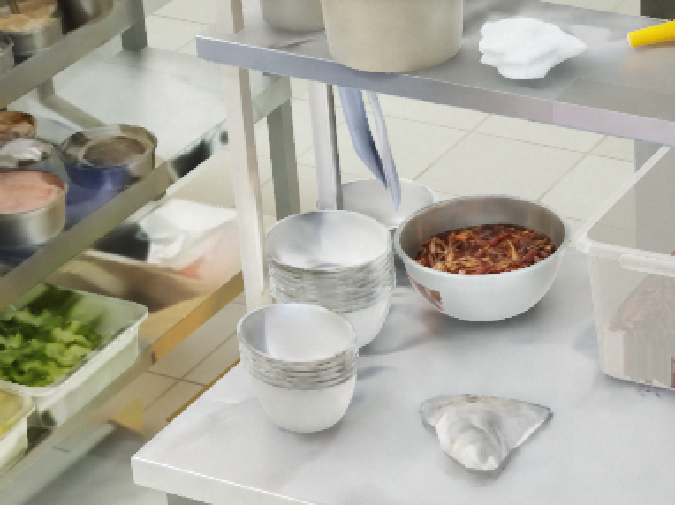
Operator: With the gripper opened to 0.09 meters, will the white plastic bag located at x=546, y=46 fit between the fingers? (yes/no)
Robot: no
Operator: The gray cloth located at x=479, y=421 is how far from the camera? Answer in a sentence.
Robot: Its depth is about 2.98 meters.
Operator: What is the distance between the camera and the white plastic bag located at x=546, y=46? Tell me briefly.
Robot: Somewhere near 2.76 meters.
